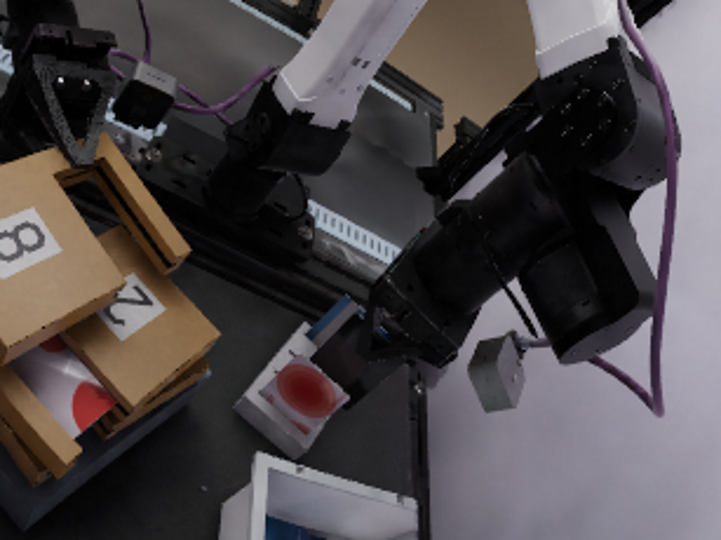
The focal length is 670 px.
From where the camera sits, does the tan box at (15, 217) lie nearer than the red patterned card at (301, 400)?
Yes
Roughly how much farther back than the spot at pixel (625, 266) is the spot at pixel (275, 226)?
Just about 34.9 centimetres.
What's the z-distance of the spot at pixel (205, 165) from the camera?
It's about 68.2 centimetres away.
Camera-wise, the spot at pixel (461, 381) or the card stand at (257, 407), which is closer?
The card stand at (257, 407) is the nearer one.
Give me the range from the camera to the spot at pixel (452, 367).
78.2 centimetres, roughly.
